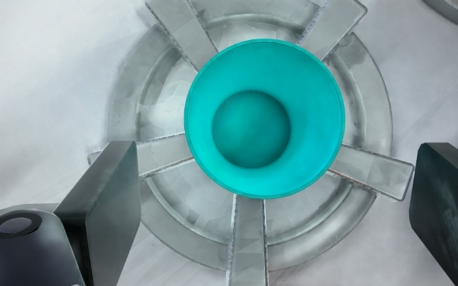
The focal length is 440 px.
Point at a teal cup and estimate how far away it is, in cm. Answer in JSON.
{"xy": [268, 118], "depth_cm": 19.8}
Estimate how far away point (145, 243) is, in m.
0.212
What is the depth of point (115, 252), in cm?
8.6
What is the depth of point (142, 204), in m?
0.200
